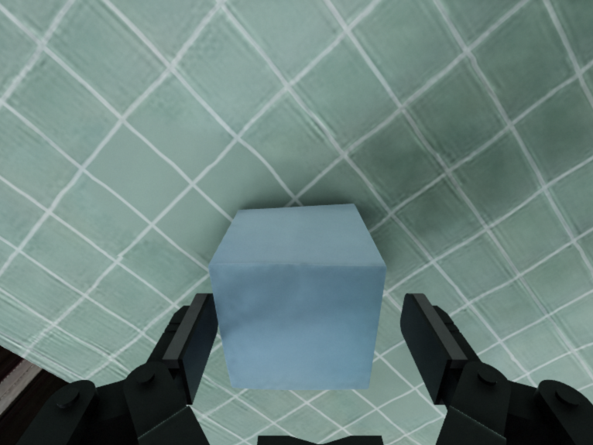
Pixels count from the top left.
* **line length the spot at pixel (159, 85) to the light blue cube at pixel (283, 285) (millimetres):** 121
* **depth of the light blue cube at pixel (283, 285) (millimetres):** 113
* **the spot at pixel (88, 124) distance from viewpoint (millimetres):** 153
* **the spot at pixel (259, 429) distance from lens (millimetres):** 255
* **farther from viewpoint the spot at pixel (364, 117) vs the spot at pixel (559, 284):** spot at pixel (559, 284)
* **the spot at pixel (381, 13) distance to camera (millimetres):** 135
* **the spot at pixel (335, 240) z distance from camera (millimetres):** 129
